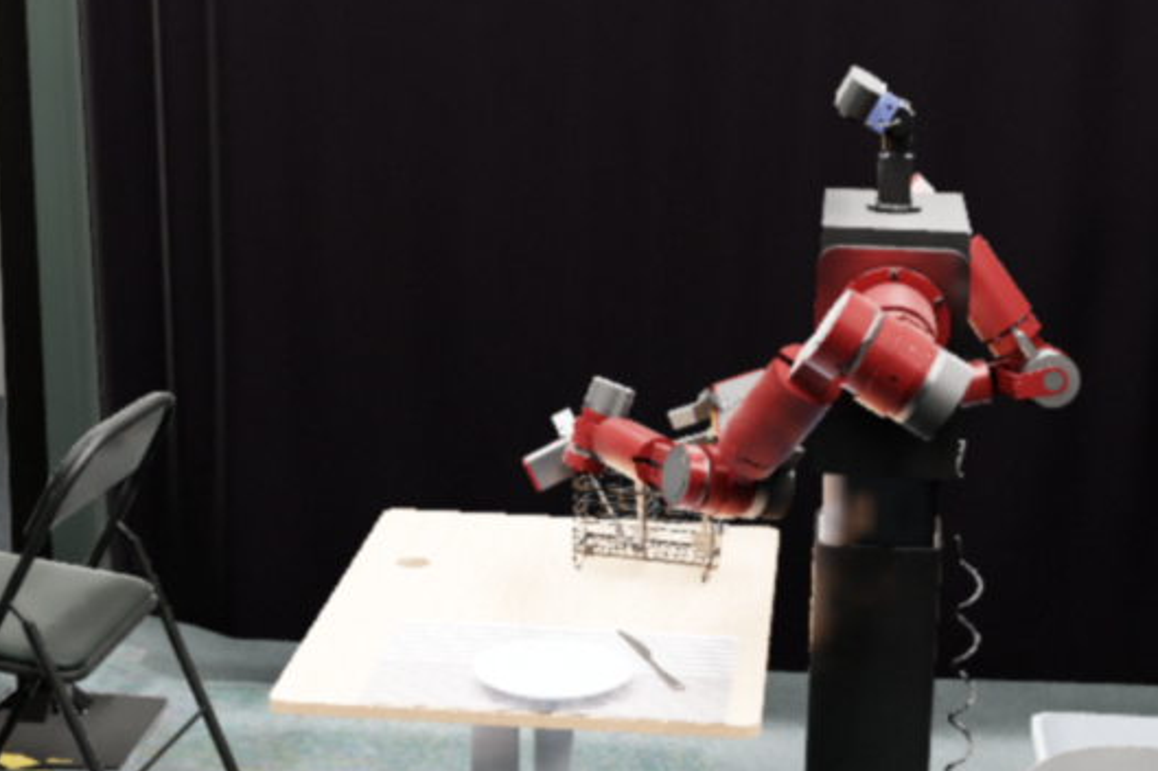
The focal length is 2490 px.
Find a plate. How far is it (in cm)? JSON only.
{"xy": [568, 677], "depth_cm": 309.3}
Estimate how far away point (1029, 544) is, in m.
4.502
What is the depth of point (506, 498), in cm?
453.6
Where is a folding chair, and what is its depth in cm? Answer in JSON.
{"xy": [84, 614], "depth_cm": 400.7}
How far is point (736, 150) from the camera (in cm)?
429.9
